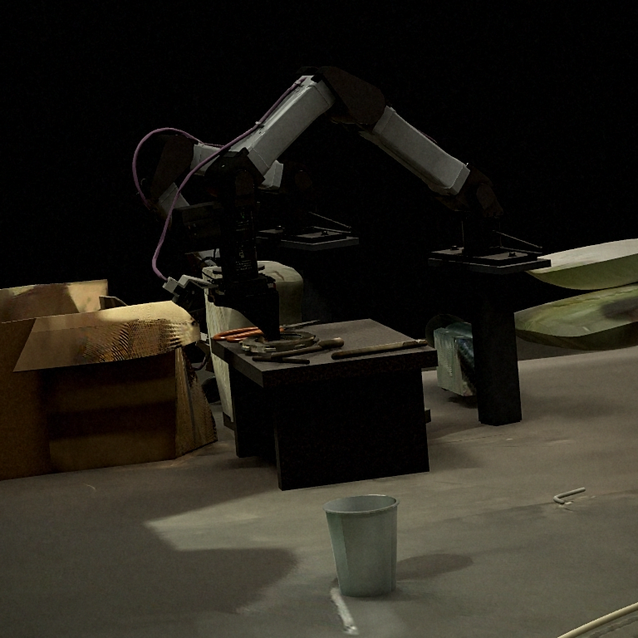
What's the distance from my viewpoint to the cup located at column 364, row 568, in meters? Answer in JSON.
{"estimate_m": 3.07}
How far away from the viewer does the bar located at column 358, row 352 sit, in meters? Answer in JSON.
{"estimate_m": 3.76}
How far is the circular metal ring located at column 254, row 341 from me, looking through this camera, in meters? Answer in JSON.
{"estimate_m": 3.89}
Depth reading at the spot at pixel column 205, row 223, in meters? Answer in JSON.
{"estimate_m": 3.85}
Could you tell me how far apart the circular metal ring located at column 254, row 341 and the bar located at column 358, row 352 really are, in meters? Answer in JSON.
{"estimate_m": 0.20}
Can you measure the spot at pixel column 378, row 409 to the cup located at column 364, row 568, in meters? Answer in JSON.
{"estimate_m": 0.73}
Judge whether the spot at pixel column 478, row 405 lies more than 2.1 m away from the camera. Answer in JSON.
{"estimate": true}
